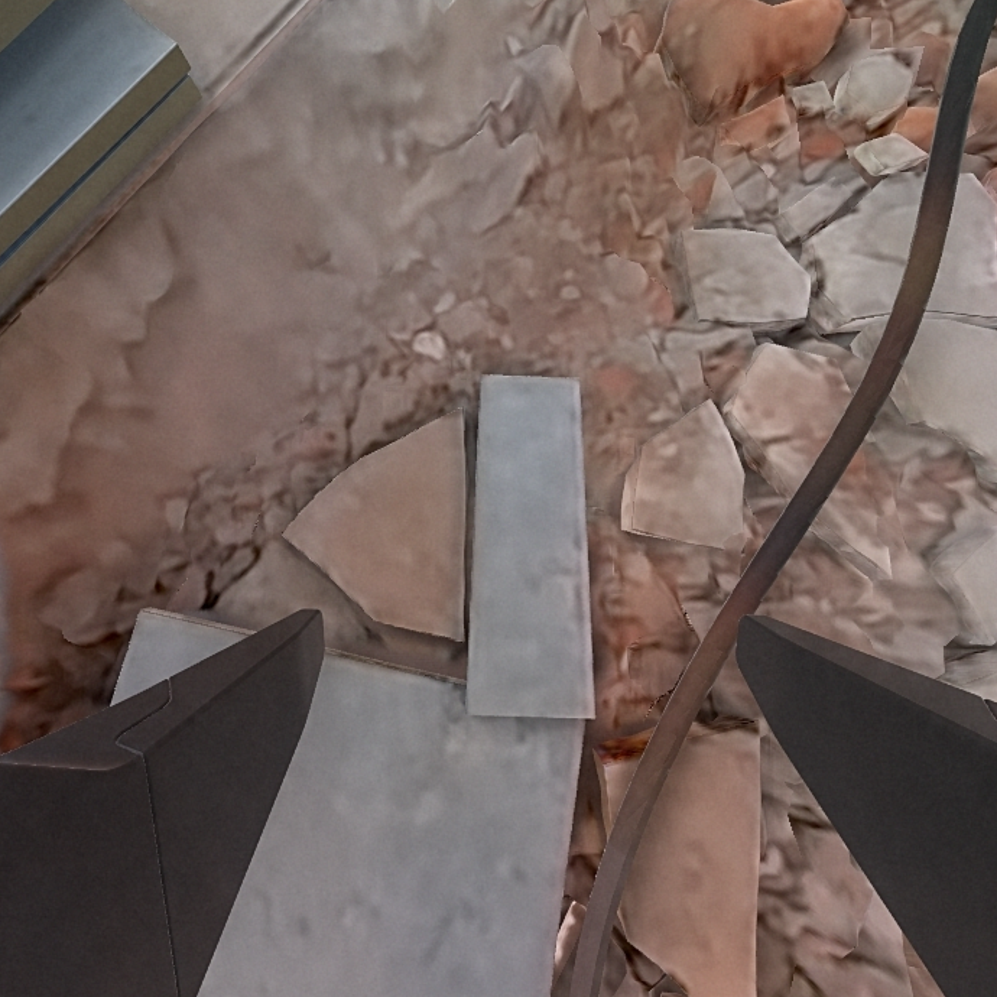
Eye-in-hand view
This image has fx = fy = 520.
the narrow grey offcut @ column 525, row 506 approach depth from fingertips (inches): 2.0
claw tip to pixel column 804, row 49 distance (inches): 9.2
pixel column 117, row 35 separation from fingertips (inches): 6.8
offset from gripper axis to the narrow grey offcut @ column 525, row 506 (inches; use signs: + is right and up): 0.2, 0.5
